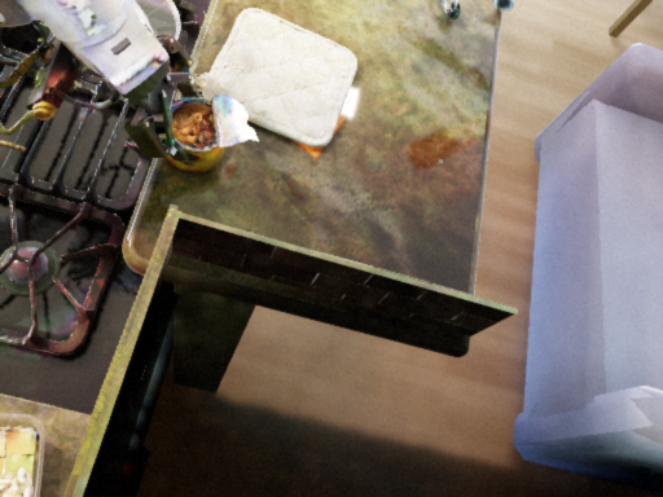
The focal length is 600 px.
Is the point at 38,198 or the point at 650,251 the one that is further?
the point at 650,251

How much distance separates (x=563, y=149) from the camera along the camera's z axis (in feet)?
6.99

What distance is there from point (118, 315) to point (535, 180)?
6.158 ft

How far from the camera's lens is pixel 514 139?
7.936 feet

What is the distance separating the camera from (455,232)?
909 millimetres

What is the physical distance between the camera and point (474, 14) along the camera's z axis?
1.09 metres

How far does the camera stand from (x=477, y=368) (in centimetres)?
202.1

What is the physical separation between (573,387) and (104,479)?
4.355ft

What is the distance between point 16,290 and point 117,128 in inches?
11.39

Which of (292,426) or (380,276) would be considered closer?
(380,276)

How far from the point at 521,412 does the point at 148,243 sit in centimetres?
159.2

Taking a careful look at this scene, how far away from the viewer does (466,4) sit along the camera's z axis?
109.1 centimetres

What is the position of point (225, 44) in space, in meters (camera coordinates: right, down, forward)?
(-0.160, -0.309, 0.913)

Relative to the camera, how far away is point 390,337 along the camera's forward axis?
83.5cm

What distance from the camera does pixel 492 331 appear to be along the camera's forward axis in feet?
6.84

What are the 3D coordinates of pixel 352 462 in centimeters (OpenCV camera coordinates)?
(6.4, 64.4, 181.3)

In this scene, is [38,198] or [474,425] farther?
[474,425]
